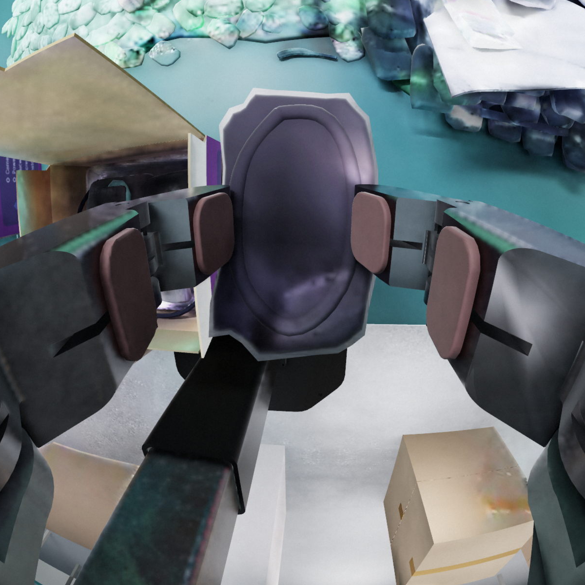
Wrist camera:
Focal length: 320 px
[request] Checking: how far is the white flat sheet @ [562, 50] from point [190, 422]? Round it. Tell me briefly.
[reply] Roughly 0.62 m in a straight line.
[request] Now find how far point [126, 118] is from point [393, 282]. Round it. Tell me briefly.
[reply] About 0.19 m, straight-line.
[request] Find the depth of point [126, 118]. Round it. Answer in a sentence.
[reply] That's 0.17 m.
[request] I want to know how far point [286, 293] is from point [345, 107]. Round it. Tell me briefly.
[reply] Around 0.10 m, point to point.
[request] What is the distance between the camera and the white flat sheet @ [562, 50]? Round it. Answer in a sentence.
[reply] Its depth is about 0.15 m.
[request] What depth would a depth sensor at the camera report for point [393, 282]? Round it. Answer in a sentence.
[reply] It's about 0.11 m away.
[request] Estimate how far point [152, 534] lies from point [217, 420] in the physical scene. Round it. Tell me briefly.
[reply] Looks like 0.21 m.
[request] From where the camera stands, is point [217, 420] or point [152, 534] closer? Answer in a sentence.
[reply] It's point [152, 534].
